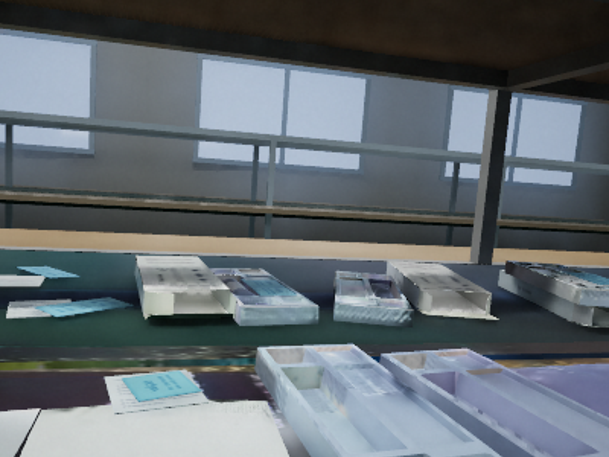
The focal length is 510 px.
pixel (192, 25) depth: 100.8 centimetres
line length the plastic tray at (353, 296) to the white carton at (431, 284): 15.2 centimetres
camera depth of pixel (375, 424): 34.7 centimetres
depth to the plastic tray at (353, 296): 70.4 centimetres
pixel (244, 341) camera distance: 54.4 centimetres
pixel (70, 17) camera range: 96.7 centimetres
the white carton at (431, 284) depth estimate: 78.9 centimetres
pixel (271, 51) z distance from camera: 107.4 centimetres
